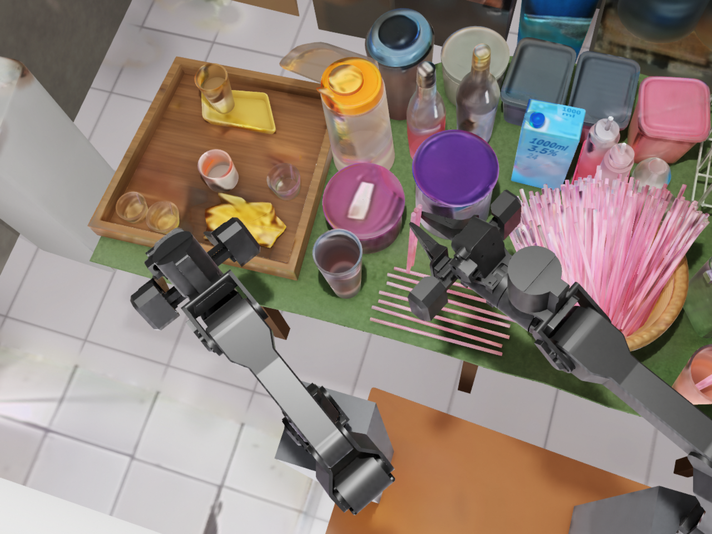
Weighing the small glass at x=280, y=183 against pixel x=538, y=232 for camera distance, the nearer is pixel x=538, y=232.
The scene depth at pixel x=199, y=70 is 1.45 metres.
The camera sees pixel x=560, y=222 at a depth of 1.23 metres.
The z-distance from the camera to pixel x=543, y=246 is 1.23 metres.
The camera's distance to pixel x=549, y=117 comes out to 1.25 metres.
The distance between the lens and pixel x=497, y=344 is 1.33 metres.
